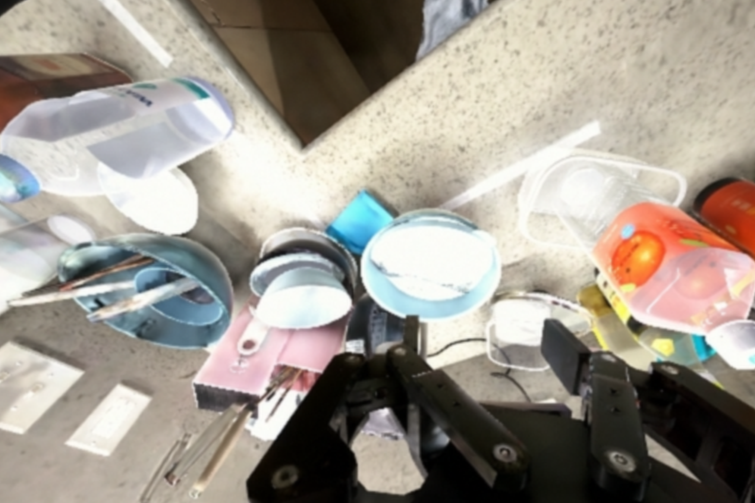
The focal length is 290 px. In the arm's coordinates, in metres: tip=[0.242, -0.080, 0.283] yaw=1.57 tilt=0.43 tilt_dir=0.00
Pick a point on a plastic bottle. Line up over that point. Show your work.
Plastic bottle: pixel (653, 286)
Spot straight below the gripper: (447, 151)
Offset right in the image ~ 0.174 m
Offset up in the image ~ -0.043 m
Image right, in the arm's axes = (cos(yaw), sin(yaw)) = (cos(1.57), sin(1.57)) = (0.001, 1.000)
Image up, in the arm's axes = (-sin(yaw), cos(yaw)) = (-1.000, 0.001)
Move = offset right * image right + offset up * image up = 0.174 * (0.001, 1.000) + (-0.043) * (-1.000, 0.001) = (0.043, 0.174) m
Goal = tip + move = (0.242, -0.080) + (0.043, 0.174) = (0.285, 0.094) m
Distance to move = sqrt(0.043**2 + 0.174**2) = 0.179 m
Already lined up (within 0.02 m)? 0.179 >= 0.02, so no
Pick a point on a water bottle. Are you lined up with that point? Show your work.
Water bottle: pixel (135, 123)
Spot straight below the gripper: (447, 151)
Offset right in the image ~ -0.303 m
Offset up in the image ~ 0.070 m
Image right, in the arm's axes = (cos(yaw), sin(yaw)) = (cos(1.57), sin(1.57)) = (0.001, 1.000)
Image up, in the arm's axes = (-sin(yaw), cos(yaw)) = (-1.000, 0.001)
Move = offset right * image right + offset up * image up = -0.303 * (0.001, 1.000) + 0.070 * (-1.000, 0.001) = (-0.070, -0.303) m
Goal = tip + move = (0.242, -0.080) + (-0.070, -0.303) = (0.172, -0.383) m
Distance to move = sqrt((-0.070)**2 + (-0.303)**2) = 0.311 m
Lined up (within 0.02 m)? 0.311 >= 0.02, so no
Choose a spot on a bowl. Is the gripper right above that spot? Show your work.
Bowl: pixel (292, 295)
Spot straight below the gripper: (447, 151)
Offset right in the image ~ -0.273 m
Offset up in the image ~ -0.238 m
Image right, in the arm's axes = (cos(yaw), sin(yaw)) = (cos(1.57), sin(1.57)) = (0.001, 1.000)
Image up, in the arm's axes = (-sin(yaw), cos(yaw)) = (-1.000, 0.001)
Move = offset right * image right + offset up * image up = -0.273 * (0.001, 1.000) + (-0.238) * (-1.000, 0.001) = (0.238, -0.273) m
Goal = tip + move = (0.242, -0.080) + (0.238, -0.273) = (0.480, -0.353) m
Distance to move = sqrt(0.238**2 + (-0.273)**2) = 0.362 m
Lined up (within 0.02 m)? 0.362 >= 0.02, so no
